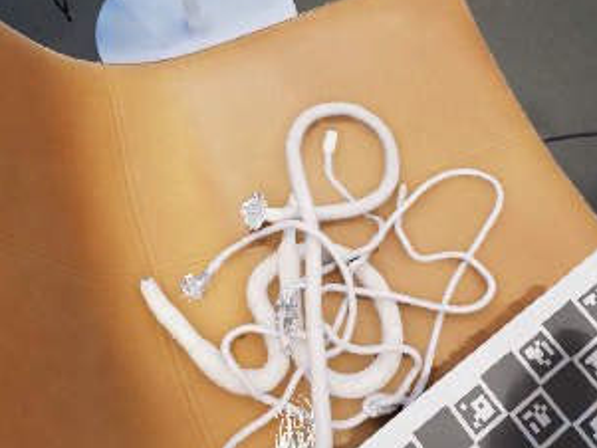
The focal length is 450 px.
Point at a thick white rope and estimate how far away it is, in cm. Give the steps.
Location: (193, 343)
Opposite edges: (139, 283), (240, 394)
Apparent span = sqrt((240 - 139)^2 + (394 - 283)^2) = 150 px
Real span ≈ 11.8 cm
Distance = focal length * real span / apparent span = 450 * 11.8 / 150 = 35.4 cm
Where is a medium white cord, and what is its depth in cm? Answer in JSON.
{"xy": [189, 286], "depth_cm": 38.3}
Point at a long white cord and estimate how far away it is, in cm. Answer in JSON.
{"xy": [381, 407], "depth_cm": 34.5}
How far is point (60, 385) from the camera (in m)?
0.243
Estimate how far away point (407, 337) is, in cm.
38.0
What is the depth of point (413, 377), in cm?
36.0
